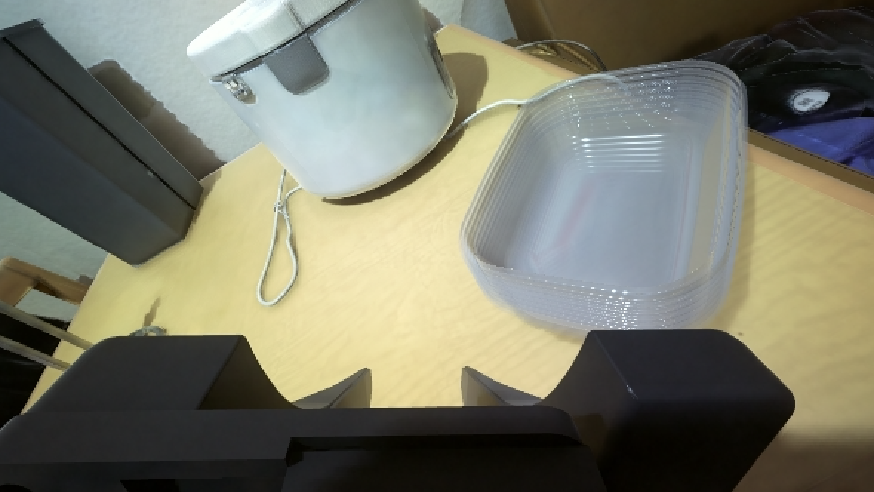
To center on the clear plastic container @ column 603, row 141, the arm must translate right.
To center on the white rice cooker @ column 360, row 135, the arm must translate left.
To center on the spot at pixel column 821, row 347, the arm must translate right.
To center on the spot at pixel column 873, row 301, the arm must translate right.
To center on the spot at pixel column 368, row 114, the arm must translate left.
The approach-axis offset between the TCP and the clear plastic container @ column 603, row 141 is 21.0 cm.
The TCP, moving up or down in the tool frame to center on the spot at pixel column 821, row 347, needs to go 3.0 cm down.
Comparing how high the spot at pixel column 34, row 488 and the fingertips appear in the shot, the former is lower.
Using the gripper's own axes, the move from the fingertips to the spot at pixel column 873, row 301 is 25.4 cm right, 1.0 cm down and 5.2 cm forward.
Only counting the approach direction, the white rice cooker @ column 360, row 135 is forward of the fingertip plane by 30.9 cm.
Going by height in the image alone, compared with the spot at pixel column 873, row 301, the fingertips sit lower.
